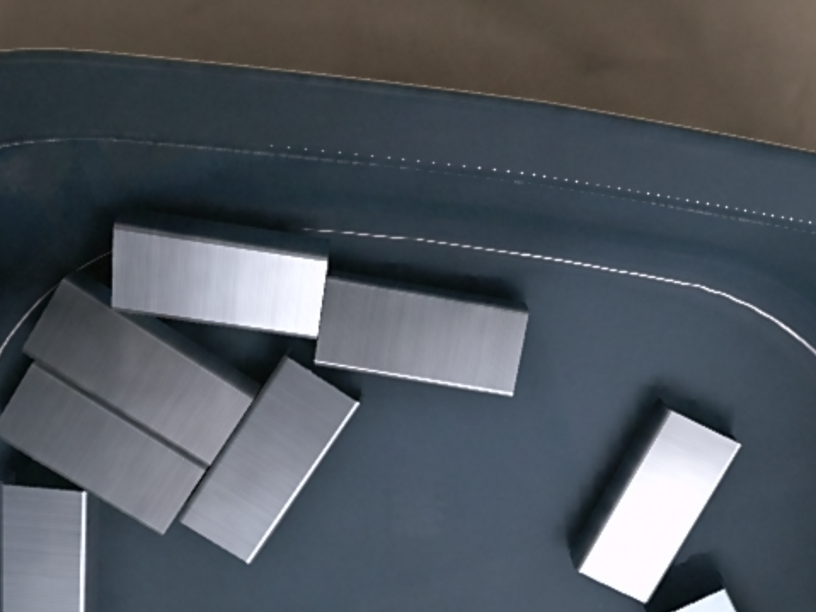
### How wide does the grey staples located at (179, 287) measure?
14 mm

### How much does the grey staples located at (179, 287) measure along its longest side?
28 mm

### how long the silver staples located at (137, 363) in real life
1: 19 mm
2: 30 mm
2

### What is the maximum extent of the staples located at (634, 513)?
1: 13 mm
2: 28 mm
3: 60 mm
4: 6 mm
2

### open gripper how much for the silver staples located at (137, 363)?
14 mm

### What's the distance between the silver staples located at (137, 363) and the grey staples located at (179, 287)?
13 mm

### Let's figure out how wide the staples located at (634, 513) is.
14 mm

